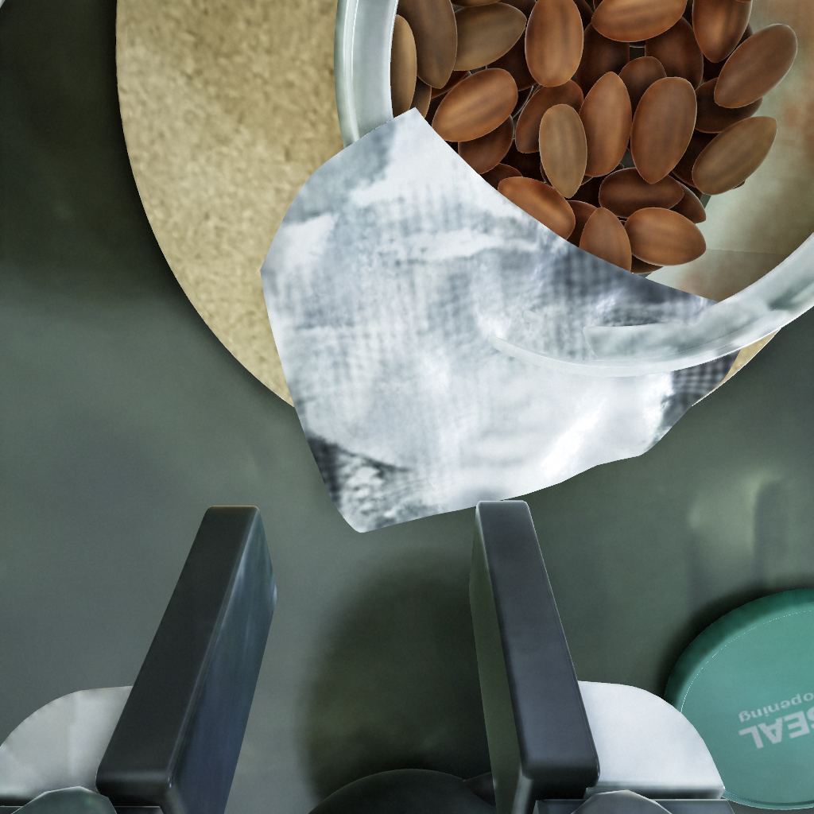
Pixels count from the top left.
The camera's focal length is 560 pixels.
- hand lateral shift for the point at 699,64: 62 millimetres to the right.
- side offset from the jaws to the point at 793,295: 65 millimetres to the right.
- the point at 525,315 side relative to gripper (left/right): Right.
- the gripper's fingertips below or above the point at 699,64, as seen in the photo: Below.
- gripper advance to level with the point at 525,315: 20 millimetres.
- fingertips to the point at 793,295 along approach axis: 20 millimetres.
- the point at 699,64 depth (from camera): 108 millimetres.
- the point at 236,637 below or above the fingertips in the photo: Below.
